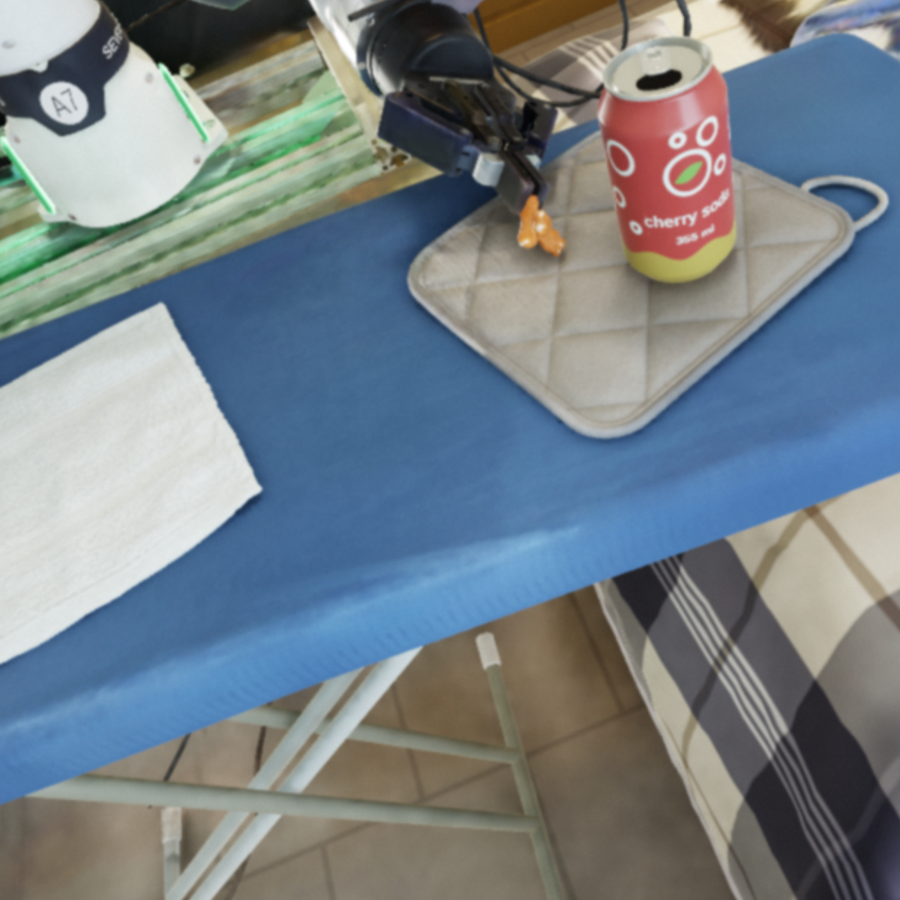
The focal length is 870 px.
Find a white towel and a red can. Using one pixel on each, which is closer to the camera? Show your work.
White towel: at (110, 442), depth ≈ 54.1 cm
Red can: at (671, 158), depth ≈ 42.7 cm
Compare the depths: 42.7 < 54.1
Closer to the camera: red can
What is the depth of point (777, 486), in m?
0.433
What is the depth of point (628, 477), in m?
0.437
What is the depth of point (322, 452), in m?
0.497
